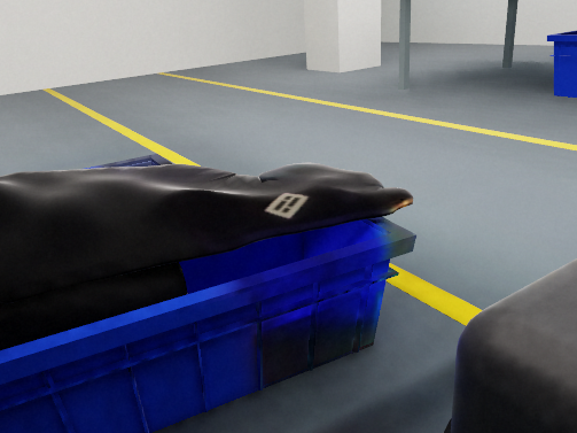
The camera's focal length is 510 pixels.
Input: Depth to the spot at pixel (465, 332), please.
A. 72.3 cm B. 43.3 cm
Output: B.
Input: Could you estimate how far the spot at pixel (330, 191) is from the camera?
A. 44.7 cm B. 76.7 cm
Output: B.
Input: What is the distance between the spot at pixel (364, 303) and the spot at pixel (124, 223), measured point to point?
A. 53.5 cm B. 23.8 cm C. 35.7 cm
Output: C.
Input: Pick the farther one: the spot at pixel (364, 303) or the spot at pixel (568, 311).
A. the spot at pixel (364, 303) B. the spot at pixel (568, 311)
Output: A.
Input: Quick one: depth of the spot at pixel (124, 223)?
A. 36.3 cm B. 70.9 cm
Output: B.
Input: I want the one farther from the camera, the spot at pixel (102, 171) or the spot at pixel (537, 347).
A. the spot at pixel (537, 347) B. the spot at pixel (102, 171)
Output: B.
